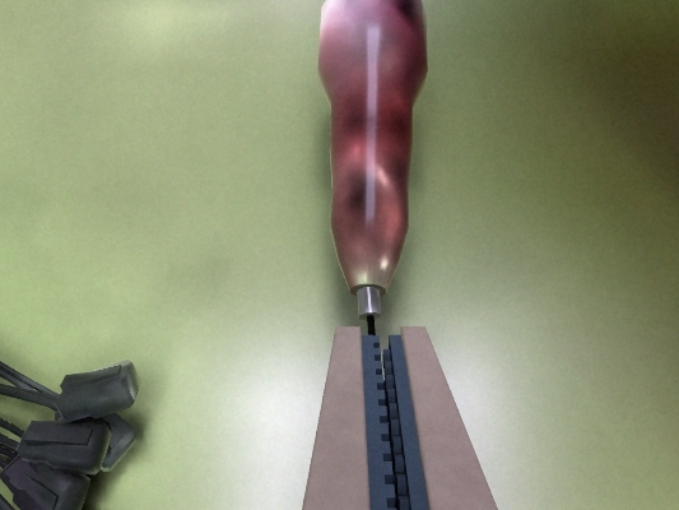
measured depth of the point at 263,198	181mm.
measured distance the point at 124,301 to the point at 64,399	35mm.
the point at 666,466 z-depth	145mm.
